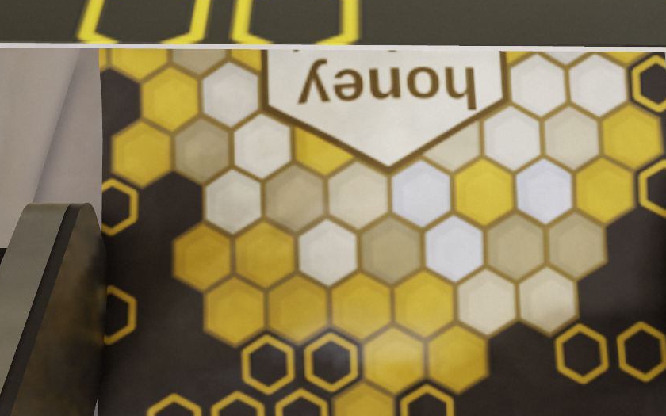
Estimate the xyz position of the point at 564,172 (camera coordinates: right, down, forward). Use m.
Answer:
(0.030, -0.005, 0.108)

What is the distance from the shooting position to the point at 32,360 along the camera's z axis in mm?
83

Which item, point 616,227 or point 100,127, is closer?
point 616,227

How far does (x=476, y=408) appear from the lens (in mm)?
107

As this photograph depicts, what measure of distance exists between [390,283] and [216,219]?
24 millimetres

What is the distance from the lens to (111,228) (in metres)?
0.110

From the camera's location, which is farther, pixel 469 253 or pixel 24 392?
pixel 469 253

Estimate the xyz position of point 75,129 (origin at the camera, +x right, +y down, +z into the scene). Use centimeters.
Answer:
(-5.2, -1.6, 16.9)

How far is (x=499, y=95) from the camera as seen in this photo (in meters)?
0.108

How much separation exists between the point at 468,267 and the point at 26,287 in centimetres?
5.3

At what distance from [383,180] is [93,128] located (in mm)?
85

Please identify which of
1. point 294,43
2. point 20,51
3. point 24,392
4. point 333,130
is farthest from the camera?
point 20,51

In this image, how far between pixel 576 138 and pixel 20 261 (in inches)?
2.74

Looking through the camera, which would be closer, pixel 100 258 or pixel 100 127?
pixel 100 258

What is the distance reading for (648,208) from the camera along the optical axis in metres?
0.109

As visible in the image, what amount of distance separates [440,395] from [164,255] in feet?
0.131

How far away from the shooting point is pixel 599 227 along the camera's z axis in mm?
109

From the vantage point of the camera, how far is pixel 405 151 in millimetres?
105

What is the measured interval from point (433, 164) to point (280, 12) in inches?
2.01

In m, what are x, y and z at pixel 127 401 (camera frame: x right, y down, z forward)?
(-0.026, 0.024, 0.107)

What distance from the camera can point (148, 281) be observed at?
109mm

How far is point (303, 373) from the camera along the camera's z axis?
0.108m

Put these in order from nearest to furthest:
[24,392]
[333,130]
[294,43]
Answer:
[294,43]
[24,392]
[333,130]
